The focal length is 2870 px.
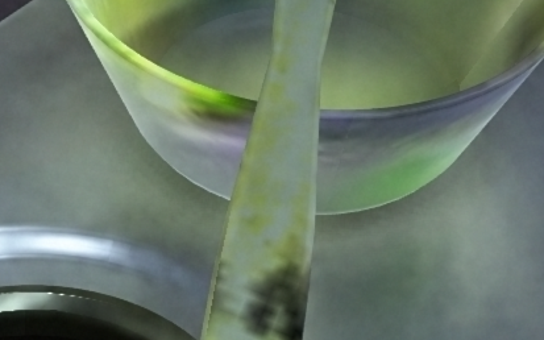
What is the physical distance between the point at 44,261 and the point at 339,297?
0.07 metres

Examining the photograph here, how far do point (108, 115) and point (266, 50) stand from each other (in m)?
0.04

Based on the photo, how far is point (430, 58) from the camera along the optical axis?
26.46 inches

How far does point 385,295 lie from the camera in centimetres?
62.5

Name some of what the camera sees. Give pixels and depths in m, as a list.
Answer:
- utensil (245, 277): 0.496 m

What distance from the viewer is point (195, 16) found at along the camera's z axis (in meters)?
0.68

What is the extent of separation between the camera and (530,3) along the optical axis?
64.3 centimetres

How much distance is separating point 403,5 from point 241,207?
0.17 metres

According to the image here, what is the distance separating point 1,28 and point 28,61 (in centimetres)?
1.2

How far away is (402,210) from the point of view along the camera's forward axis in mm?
645

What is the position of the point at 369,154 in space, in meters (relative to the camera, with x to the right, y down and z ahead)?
(0.020, -0.003, 0.604)

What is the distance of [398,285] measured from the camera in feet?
2.06

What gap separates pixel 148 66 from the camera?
0.59 metres

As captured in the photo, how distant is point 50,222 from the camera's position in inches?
25.05

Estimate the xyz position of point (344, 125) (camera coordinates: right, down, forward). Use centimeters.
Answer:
(1.5, -0.9, 58.9)
